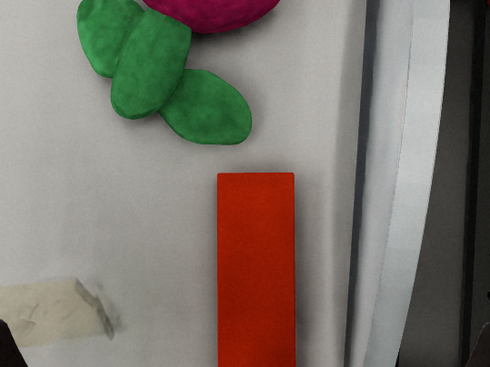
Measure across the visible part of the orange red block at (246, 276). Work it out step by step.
Physical size ≈ 2.9 cm
Opposite edges: (217, 276), (295, 276)
Size in pixels = 295 - 217 = 78 px
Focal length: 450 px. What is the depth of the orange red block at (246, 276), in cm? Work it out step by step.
Distance from the camera = focal length · physical size / size in pixels = 450 · 2.9 / 78 = 16.7 cm
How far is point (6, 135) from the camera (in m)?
0.186
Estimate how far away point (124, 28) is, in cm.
17.7
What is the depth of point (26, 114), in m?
0.185
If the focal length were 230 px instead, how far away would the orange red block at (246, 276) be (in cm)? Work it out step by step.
Distance from the camera = focal length · physical size / size in pixels = 230 · 2.9 / 78 = 8.6 cm
